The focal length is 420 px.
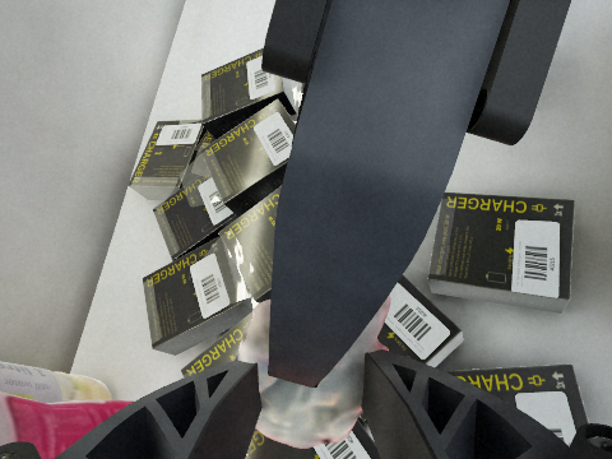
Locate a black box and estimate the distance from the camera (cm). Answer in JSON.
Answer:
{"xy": [532, 263], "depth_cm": 28.2}

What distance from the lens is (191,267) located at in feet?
1.266

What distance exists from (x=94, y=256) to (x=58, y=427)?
0.265m

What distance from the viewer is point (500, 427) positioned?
0.074 meters

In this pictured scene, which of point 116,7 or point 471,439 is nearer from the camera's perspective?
point 471,439

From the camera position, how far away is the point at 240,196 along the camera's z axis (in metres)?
0.363

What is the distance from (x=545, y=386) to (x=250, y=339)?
22.3 cm

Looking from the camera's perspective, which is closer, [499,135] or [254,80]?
[499,135]

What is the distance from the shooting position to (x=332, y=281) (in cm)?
7.2

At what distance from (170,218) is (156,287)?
7.3 centimetres

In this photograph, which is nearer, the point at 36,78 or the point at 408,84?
the point at 408,84

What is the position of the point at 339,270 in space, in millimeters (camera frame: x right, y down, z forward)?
(6, 7, 71)

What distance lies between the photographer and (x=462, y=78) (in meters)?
0.061

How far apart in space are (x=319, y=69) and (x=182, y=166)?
16.28 inches

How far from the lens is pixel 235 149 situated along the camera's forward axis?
38.5cm

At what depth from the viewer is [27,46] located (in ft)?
1.371

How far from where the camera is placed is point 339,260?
2.78 inches

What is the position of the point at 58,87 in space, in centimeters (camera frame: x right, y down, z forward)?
(-26.3, -15.1, 44.6)
